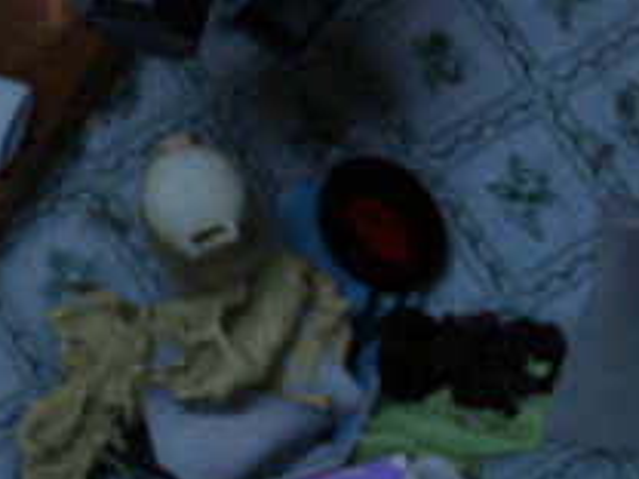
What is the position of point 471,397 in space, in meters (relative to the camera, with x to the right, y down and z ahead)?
(0.089, 0.093, 1.679)

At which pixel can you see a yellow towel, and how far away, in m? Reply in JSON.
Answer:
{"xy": [62, 431], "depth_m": 1.661}

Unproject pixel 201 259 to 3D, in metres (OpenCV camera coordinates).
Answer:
(-0.065, 0.011, 1.578)

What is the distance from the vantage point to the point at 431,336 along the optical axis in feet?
5.550

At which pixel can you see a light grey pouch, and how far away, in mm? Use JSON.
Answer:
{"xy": [634, 317], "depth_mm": 1677}

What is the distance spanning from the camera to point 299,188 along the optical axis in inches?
68.09

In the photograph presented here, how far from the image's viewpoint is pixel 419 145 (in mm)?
1736

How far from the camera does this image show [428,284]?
171.6cm

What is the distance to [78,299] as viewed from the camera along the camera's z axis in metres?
1.707

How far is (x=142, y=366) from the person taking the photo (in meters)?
1.625

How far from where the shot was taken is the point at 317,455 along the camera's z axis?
5.560ft

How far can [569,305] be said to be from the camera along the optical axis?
170.8 centimetres
